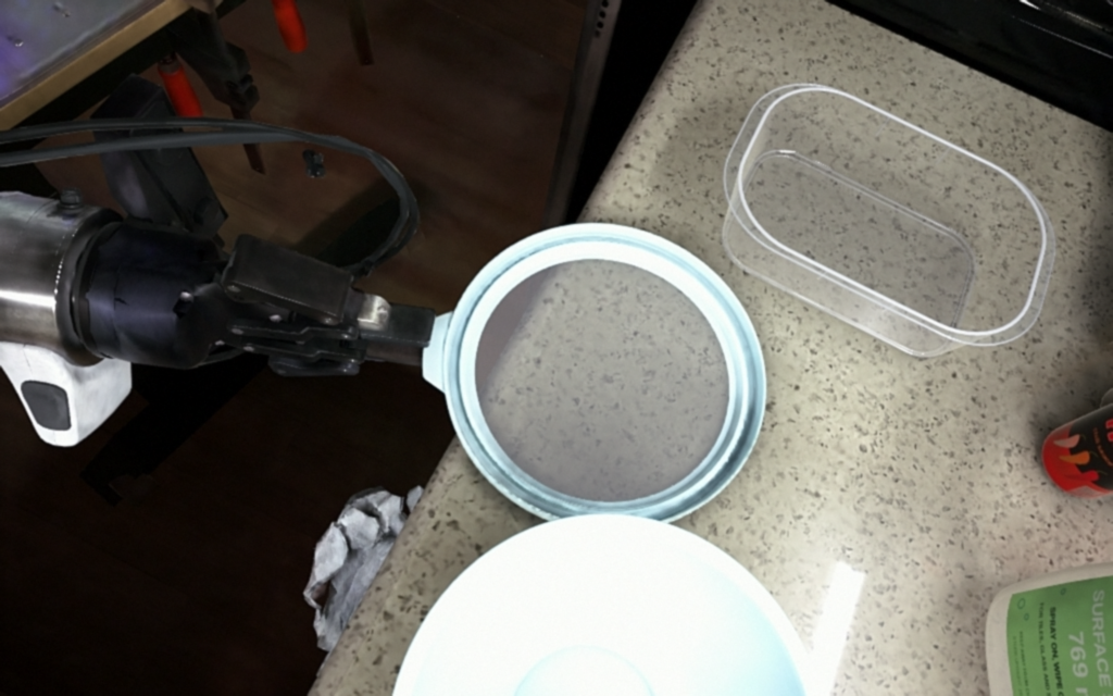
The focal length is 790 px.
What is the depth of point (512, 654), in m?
0.398
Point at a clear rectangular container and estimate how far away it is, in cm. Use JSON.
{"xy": [885, 291], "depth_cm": 51.6}
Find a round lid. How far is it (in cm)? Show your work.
Location: (643, 385)
Endpoints: (488, 263), (718, 493)
Size in the image = √((718 - 488)² + (493 - 263)²) = 325 px
True size ≈ 19.2 cm
Distance from the camera = focal length × true size / size in the image = 790 × 19.2 / 325 = 46.7 cm
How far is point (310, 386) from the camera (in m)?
1.329
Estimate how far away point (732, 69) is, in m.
0.576
